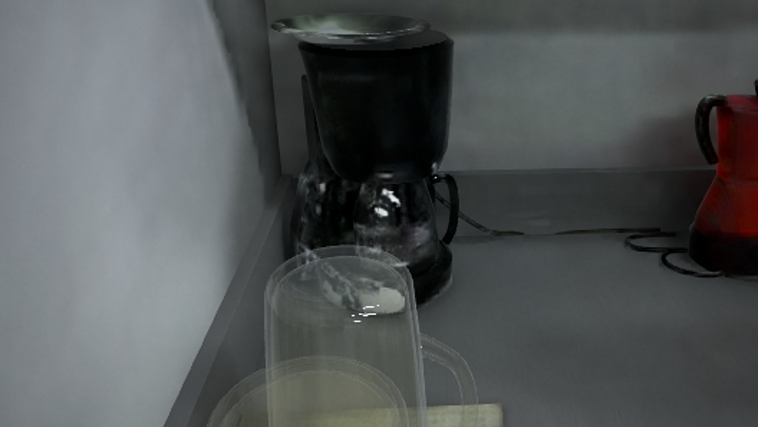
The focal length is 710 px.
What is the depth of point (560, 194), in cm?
105.1
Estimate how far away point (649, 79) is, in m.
1.01
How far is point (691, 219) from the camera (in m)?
1.08
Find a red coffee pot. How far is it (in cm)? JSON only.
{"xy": [742, 184], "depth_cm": 92.9}
